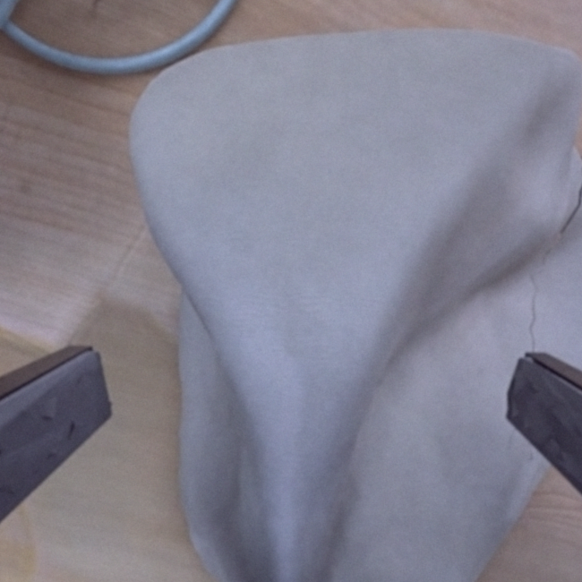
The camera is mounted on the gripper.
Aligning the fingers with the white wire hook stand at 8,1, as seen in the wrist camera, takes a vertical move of 5.1 inches up.
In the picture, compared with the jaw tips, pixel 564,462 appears lower.
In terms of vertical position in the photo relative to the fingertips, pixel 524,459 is further down.
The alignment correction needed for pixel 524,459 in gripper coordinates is 3.5 inches right and 2.5 inches down.
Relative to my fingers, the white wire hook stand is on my left.
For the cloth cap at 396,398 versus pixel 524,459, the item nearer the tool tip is the cloth cap.
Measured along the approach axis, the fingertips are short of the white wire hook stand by 5.4 inches.
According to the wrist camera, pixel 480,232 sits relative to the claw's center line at 1.2 inches up.
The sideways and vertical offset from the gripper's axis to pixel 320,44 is 0.1 inches right and 2.8 inches up.
